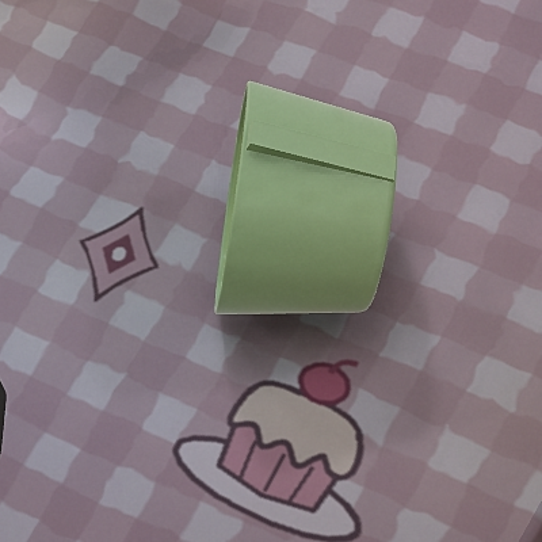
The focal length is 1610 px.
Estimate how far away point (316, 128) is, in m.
0.428
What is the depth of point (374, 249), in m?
0.424
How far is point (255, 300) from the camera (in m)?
0.435
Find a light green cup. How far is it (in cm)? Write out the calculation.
Position in the image: (316, 195)
Endpoints: (294, 312), (324, 102)
Size in the image = √((324 - 294)² + (312 - 102)²) = 212 px
Physical size ≈ 5.8 cm
Depth = focal length · physical size / size in the image = 1610 · 5.8 / 212 = 44.0 cm
